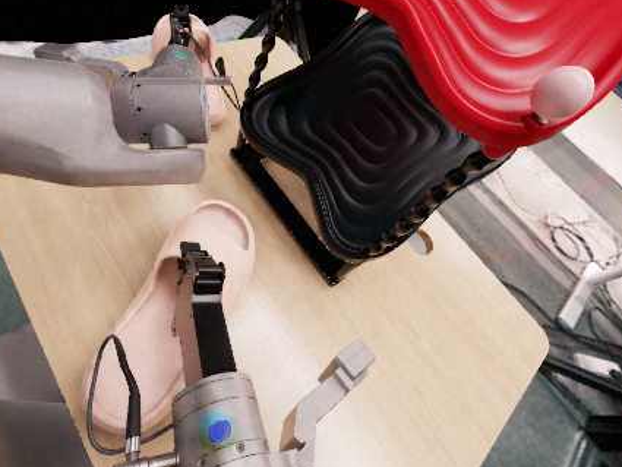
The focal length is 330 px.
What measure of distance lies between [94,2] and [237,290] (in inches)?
52.59

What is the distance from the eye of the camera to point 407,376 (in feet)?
1.497

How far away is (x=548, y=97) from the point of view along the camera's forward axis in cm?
19.7

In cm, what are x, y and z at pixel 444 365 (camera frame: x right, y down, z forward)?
(18.4, 18.2, 48.4)

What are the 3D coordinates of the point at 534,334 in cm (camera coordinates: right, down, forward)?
(36.3, 16.2, 57.0)

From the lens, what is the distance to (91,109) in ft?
0.720

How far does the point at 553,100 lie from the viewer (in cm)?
19.5

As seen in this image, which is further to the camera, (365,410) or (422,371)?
(422,371)

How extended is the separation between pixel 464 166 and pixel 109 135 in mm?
277

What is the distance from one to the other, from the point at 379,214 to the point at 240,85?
0.384 metres

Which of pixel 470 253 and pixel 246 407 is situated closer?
pixel 246 407

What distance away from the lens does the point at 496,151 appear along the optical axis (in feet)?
0.784

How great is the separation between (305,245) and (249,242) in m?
0.099

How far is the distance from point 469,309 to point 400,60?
1.292ft

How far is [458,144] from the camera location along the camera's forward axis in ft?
1.416

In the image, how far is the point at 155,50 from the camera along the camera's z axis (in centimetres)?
52.7

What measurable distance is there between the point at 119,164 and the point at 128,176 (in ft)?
0.039

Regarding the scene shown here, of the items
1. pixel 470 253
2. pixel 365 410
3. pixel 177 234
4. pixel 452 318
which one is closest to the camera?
pixel 177 234

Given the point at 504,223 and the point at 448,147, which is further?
the point at 504,223

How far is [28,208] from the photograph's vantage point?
37.6 centimetres

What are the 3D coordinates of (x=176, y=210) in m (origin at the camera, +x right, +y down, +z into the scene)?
(-0.189, -0.034, 0.443)

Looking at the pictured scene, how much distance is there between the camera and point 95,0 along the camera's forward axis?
1077 millimetres

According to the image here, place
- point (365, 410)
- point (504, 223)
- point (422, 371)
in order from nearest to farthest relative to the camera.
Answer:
point (365, 410) → point (422, 371) → point (504, 223)
